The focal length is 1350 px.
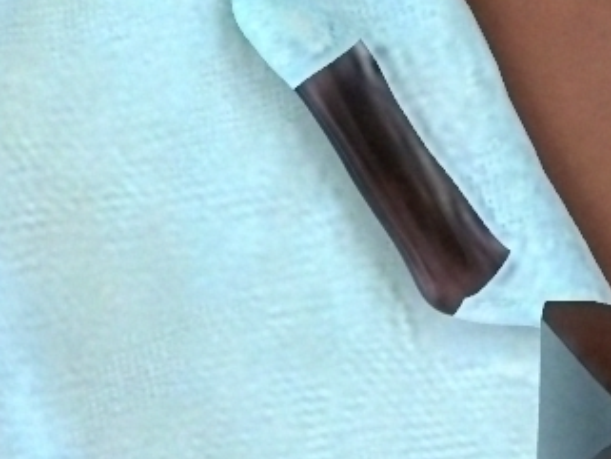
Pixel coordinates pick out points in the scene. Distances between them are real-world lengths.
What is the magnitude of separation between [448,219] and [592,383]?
12.8 cm

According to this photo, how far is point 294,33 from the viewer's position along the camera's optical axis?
8.58 inches

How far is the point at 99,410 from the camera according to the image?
25.0 centimetres

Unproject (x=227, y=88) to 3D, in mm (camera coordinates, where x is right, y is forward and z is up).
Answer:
(-14, 235, 25)

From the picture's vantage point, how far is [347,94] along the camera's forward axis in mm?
221

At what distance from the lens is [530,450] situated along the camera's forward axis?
9.96 inches

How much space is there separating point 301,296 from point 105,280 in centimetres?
3.6

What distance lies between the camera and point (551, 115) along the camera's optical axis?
242 mm

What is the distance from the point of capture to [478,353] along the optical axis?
0.811 ft

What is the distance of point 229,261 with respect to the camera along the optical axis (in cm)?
24.6

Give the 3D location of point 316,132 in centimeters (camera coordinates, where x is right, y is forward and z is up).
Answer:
(0.2, 23.6, 1.7)

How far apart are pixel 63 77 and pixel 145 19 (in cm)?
1.8

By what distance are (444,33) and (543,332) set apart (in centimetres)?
11.0

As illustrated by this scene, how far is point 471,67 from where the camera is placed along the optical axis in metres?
0.228

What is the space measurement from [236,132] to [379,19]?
0.106 ft

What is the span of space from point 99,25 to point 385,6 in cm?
5.0

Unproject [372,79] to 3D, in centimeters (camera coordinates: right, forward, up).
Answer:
(1.1, 22.4, 2.5)

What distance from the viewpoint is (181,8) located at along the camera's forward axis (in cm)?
23.2
